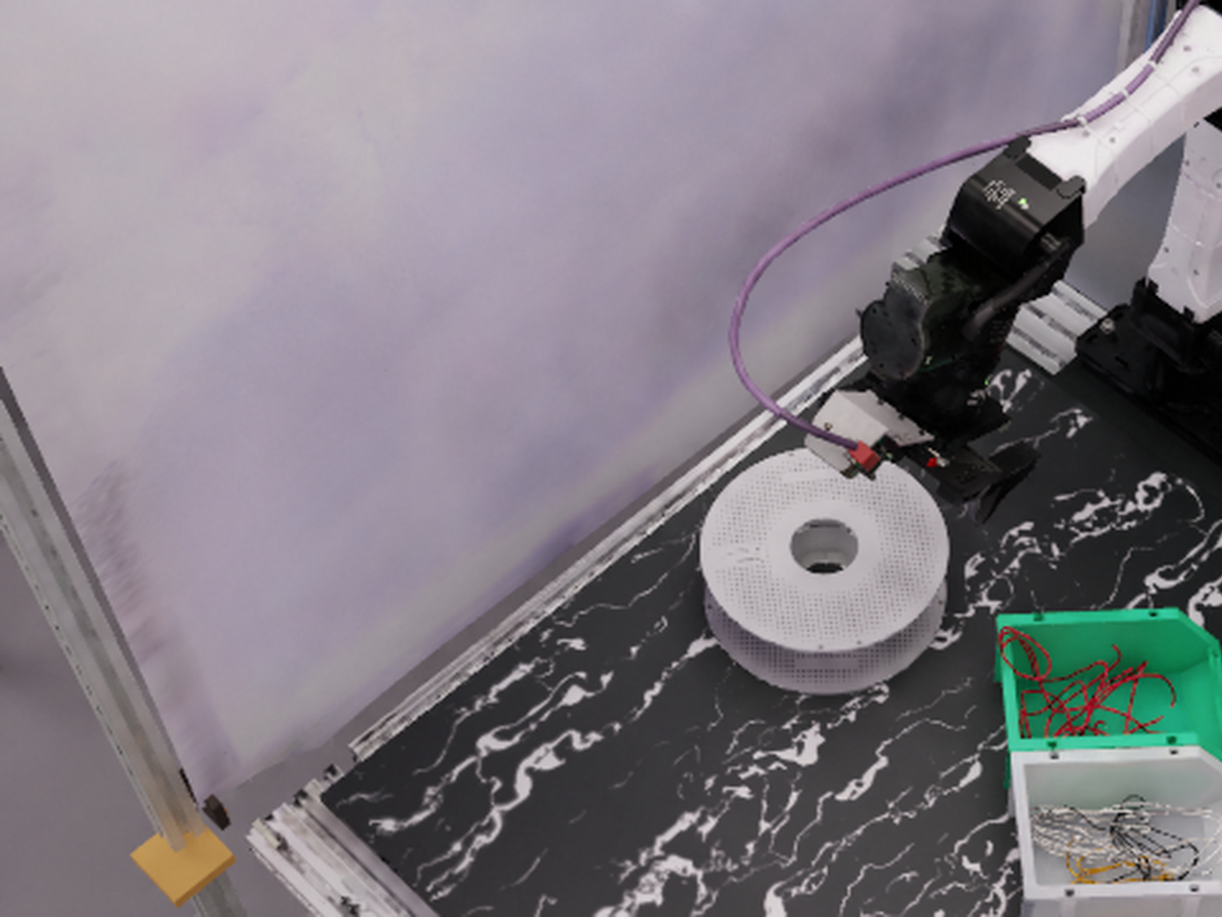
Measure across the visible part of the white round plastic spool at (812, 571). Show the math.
Actual size ≈ 19.4 cm
Edge pixels: (702, 571), (946, 571)
Size in pixels = 946 - 702 = 244 px
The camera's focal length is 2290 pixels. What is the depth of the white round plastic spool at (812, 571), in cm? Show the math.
Distance from the camera = focal length · actual size / size in pixels = 2290 · 19.4 / 244 = 182.1 cm
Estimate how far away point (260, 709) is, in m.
1.780
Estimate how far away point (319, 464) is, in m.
1.665
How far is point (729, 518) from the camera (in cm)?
185.6
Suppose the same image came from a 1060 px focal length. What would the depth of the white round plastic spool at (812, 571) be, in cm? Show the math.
Distance from the camera = focal length · actual size / size in pixels = 1060 · 19.4 / 244 = 84.3 cm
